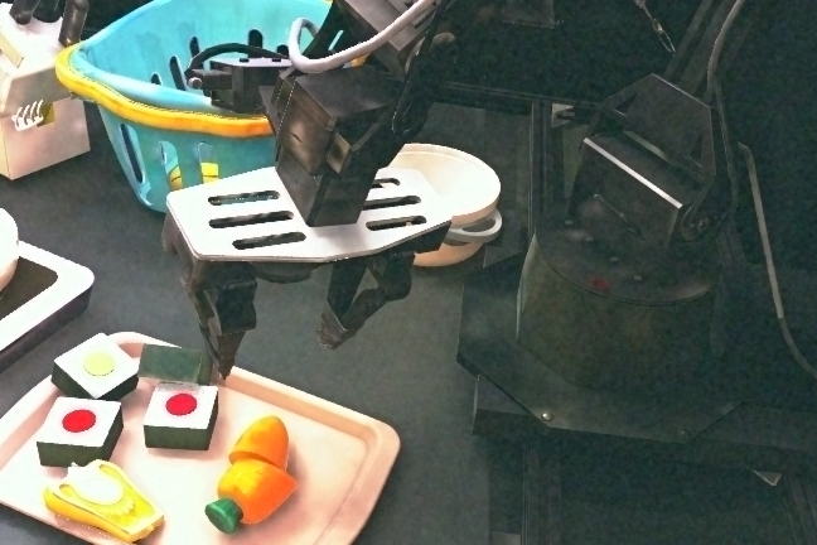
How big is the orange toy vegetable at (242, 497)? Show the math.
Physical size ≈ 4.4 cm
Edge pixels: (215, 525), (274, 466)
Size in the image = √((274 - 215)² + (525 - 466)²) = 83 px
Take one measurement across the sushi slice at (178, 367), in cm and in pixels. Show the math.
Physical size ≈ 4.6 cm
Edge pixels: (139, 363), (211, 371)
Size in the image = √((211 - 139)² + (371 - 363)²) = 72 px
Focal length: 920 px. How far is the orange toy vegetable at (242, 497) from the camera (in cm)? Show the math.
Distance = focal length · physical size / size in the image = 920 · 4.4 / 83 = 48.8 cm
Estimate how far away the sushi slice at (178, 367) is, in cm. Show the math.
Distance = focal length · physical size / size in the image = 920 · 4.6 / 72 = 58.8 cm
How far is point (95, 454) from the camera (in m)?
0.526
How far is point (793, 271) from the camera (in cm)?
65.4
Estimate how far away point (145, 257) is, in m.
0.708
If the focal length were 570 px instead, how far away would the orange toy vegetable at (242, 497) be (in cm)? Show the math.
Distance = focal length · physical size / size in the image = 570 · 4.4 / 83 = 30.2 cm
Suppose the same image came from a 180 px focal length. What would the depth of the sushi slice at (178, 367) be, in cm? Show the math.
Distance = focal length · physical size / size in the image = 180 · 4.6 / 72 = 11.5 cm
